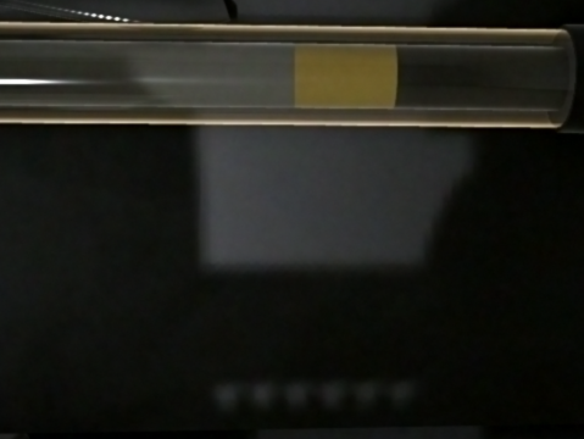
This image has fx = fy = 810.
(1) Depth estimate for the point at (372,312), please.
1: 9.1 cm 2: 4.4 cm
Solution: 1
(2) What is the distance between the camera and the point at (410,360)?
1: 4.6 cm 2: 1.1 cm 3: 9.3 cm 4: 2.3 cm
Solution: 3
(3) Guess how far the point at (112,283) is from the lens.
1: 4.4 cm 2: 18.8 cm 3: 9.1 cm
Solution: 3
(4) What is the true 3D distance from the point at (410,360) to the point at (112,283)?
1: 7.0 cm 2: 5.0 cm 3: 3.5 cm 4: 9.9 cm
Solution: 3
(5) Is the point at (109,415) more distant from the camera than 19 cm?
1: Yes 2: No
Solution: 2
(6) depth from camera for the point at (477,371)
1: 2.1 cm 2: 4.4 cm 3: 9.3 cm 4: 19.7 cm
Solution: 3
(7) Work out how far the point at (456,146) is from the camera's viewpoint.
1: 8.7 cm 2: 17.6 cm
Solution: 1
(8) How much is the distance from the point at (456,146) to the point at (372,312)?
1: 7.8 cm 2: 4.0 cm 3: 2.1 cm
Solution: 3
